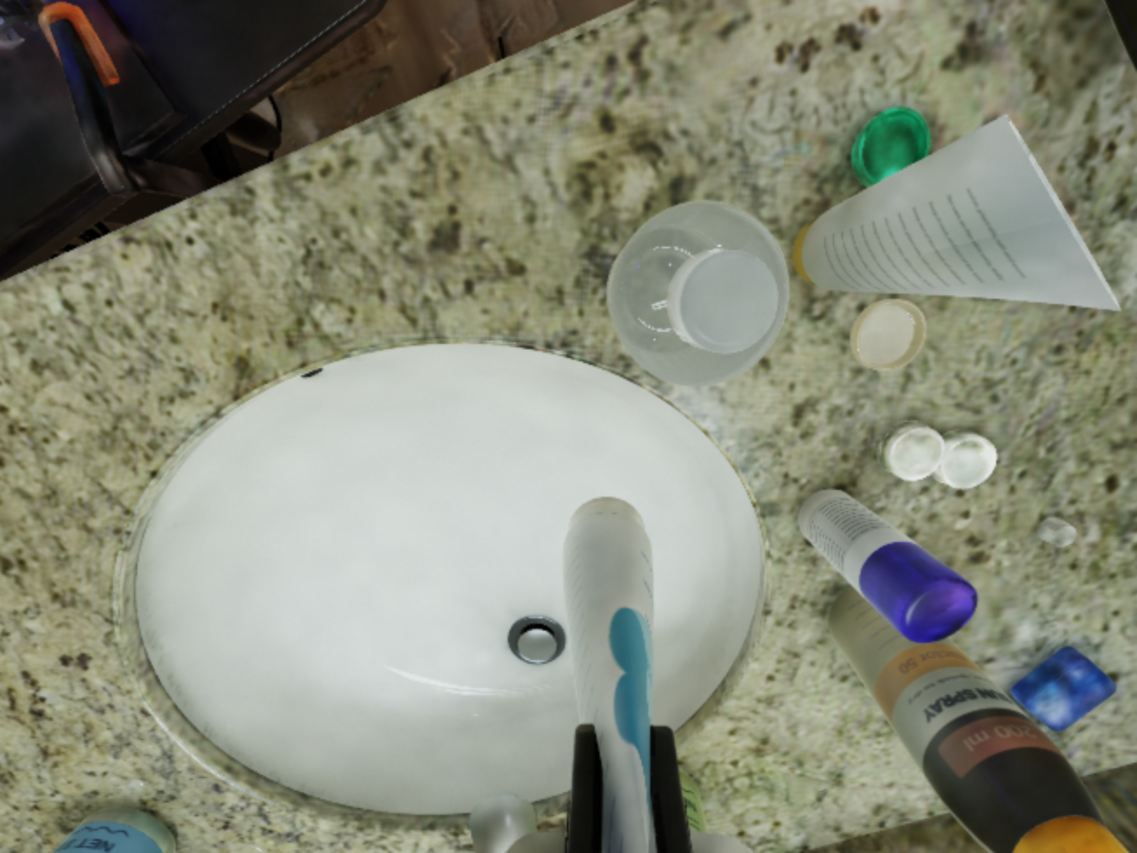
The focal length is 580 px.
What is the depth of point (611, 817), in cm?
11.1
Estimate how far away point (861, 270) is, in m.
0.231
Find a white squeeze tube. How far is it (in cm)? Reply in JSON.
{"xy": [607, 671], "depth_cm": 13.3}
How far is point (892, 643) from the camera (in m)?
0.305
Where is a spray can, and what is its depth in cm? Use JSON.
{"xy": [995, 742], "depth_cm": 23.3}
